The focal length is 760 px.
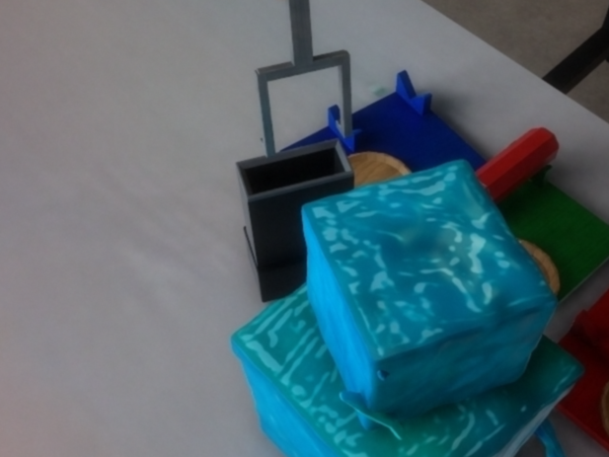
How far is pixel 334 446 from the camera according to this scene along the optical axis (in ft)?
0.814

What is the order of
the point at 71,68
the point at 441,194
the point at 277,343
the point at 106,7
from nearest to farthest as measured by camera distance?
the point at 441,194
the point at 277,343
the point at 71,68
the point at 106,7

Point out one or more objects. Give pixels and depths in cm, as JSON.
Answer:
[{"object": "lifter", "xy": [303, 41], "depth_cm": 28.7}]

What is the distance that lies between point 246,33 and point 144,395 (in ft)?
0.847

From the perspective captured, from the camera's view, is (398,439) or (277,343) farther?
(277,343)

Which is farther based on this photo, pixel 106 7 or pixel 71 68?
pixel 106 7

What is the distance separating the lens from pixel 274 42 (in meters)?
0.502

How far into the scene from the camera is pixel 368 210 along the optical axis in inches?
9.18

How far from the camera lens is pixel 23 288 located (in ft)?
1.303

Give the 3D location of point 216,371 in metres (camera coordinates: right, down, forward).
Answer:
(-0.042, 0.068, 0.366)

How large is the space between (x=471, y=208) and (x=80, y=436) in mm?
216

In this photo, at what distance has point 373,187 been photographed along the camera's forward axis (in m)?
0.238

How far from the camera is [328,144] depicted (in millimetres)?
341

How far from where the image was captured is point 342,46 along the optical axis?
49.8cm

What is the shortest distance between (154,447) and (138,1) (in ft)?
1.048

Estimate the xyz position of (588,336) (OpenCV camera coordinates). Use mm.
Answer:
(134, 51, 354)

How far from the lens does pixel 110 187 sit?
435mm

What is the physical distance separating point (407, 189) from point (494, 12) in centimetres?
153.1
